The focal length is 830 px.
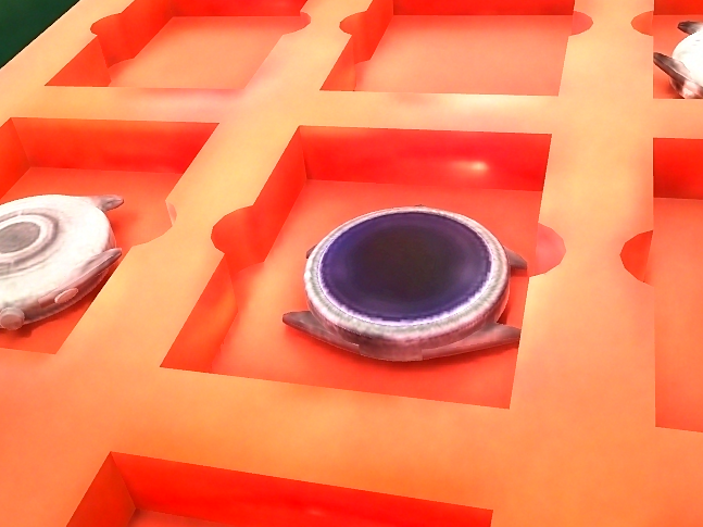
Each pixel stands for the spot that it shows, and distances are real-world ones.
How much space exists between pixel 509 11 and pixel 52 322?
178 mm

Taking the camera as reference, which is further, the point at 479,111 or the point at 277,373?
the point at 479,111

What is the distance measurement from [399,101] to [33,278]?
0.10 meters

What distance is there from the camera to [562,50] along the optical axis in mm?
253

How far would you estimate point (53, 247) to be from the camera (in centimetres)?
18.5

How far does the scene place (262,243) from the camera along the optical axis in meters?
0.19

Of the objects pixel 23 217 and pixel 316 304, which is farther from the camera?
pixel 23 217

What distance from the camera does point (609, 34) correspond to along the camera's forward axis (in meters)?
0.22

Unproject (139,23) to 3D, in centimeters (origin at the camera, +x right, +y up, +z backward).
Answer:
(-7.2, 8.1, -28.0)

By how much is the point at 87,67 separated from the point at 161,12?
0.168ft

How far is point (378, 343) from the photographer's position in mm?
155

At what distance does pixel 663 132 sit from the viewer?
0.18 meters

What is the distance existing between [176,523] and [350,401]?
36 millimetres

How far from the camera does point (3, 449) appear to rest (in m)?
0.13

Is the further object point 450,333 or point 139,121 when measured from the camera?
point 139,121

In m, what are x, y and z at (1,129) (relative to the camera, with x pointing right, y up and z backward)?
(-0.093, 0.036, -0.219)

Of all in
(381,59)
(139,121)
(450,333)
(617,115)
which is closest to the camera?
(450,333)

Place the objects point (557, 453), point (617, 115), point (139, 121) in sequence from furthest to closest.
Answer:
point (139, 121), point (617, 115), point (557, 453)

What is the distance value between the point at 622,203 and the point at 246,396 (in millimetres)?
84

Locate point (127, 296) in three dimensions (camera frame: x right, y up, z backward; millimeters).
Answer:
(-43, -6, -160)

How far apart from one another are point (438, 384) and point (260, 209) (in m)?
0.06

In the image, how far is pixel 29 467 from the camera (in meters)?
0.13

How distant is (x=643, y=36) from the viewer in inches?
8.69
